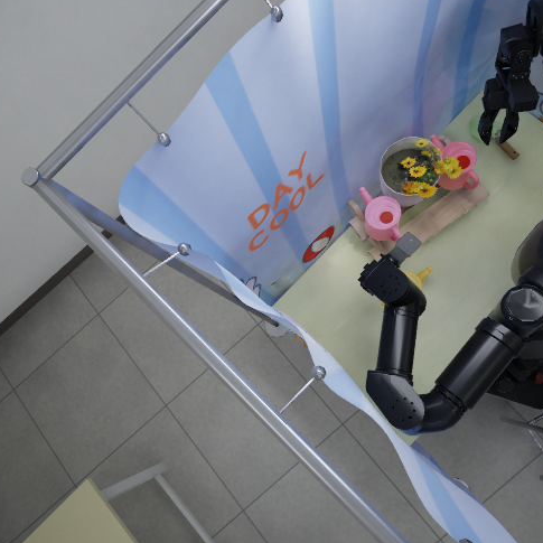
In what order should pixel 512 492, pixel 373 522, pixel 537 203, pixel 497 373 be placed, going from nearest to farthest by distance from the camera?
pixel 373 522
pixel 497 373
pixel 537 203
pixel 512 492

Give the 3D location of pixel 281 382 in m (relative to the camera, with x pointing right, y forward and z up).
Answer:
(0.046, 2.331, -0.521)

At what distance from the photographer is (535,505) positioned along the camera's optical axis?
2.069 metres

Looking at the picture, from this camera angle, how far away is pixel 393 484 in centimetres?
216.9

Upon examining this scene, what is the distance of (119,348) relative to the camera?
249.5 cm

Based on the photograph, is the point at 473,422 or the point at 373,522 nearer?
the point at 373,522

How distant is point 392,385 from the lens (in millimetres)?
985

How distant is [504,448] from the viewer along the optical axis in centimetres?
212.9

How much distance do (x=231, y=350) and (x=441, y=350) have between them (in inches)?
44.35

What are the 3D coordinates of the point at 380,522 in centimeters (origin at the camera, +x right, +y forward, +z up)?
(9.6, 44.2, -22.2)

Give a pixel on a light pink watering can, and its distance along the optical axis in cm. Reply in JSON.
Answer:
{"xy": [382, 226], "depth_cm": 139.1}

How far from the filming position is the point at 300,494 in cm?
222.1

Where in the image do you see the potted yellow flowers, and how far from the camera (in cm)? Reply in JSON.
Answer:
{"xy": [402, 158], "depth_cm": 143.8}

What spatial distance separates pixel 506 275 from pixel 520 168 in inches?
13.86

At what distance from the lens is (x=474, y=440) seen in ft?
7.064

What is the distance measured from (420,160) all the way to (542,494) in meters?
1.550

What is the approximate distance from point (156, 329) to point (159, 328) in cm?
1.9

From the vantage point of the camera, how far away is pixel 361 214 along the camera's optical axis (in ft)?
4.952

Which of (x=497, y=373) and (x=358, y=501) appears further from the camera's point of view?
(x=497, y=373)
